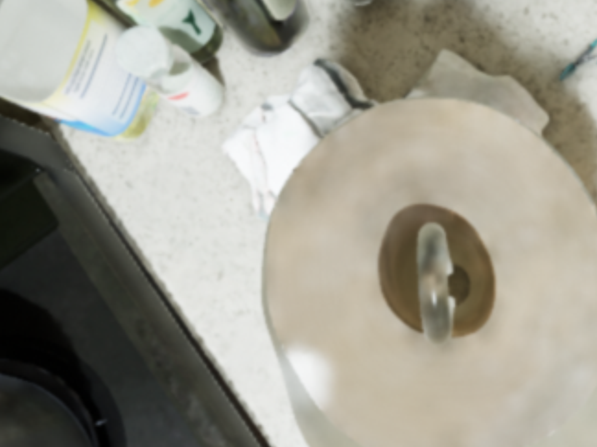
The small white container seen at x=194, y=87 is how far from the camera?
1) 18.3 inches 2) 12.2 inches
1)
Please determine how far apart the small white container seen at x=194, y=87 and the spot at pixel x=544, y=199 are.
1) 14.9 inches 2) 22.8 inches 3) 35.1 inches
1)
Using depth, how far is the white paper towel roll seen at x=586, y=424 from the large plastic bottle seen at x=15, y=39?
1) 28.4 inches 2) 17.9 inches 3) 7.1 inches 4) 11.2 inches
2)
Guess how far the large plastic bottle seen at x=15, y=39 is from the lens.
1) 16.1 inches 2) 30.8 inches
1)
Quick check: how far is the spot at pixel x=155, y=243 from the metal paper towel stand seen at x=428, y=247?
1) 10.5 inches 2) 16.7 inches 3) 42.4 inches 4) 26.6 inches
2)
What's the camera's distance to the white paper towel roll seen at x=586, y=424?
1) 8.1 inches 2) 34.1 inches 3) 3.9 inches 4) 16.6 inches
1)
Depth of the spot at pixel x=58, y=344 from the viewer?
1) 27.6 inches 2) 19.2 inches 3) 13.3 inches 4) 39.7 inches
2)
What is the true 3D distance from the spot at pixel x=175, y=96 to the spot at pixel x=312, y=190?
1) 12.9 inches 2) 8.3 inches 3) 5.4 inches 4) 19.9 inches
1)
